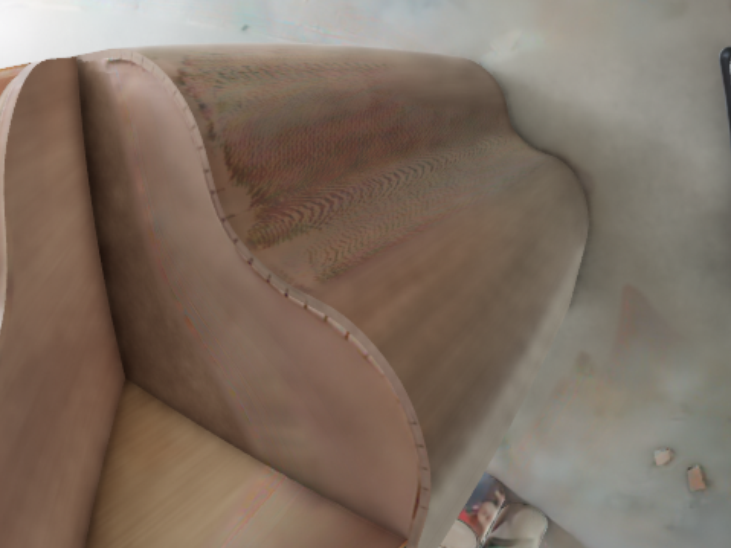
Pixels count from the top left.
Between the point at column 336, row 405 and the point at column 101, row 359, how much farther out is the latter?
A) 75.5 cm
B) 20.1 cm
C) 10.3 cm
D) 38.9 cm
C) 10.3 cm
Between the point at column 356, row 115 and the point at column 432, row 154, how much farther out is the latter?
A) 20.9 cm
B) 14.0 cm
B) 14.0 cm
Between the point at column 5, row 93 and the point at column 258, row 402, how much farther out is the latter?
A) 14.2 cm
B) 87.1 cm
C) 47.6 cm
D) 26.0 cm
A) 14.2 cm
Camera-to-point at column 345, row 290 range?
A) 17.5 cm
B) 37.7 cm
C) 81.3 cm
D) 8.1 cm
B) 37.7 cm
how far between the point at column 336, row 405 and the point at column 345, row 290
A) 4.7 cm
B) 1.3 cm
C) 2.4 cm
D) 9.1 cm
D) 9.1 cm
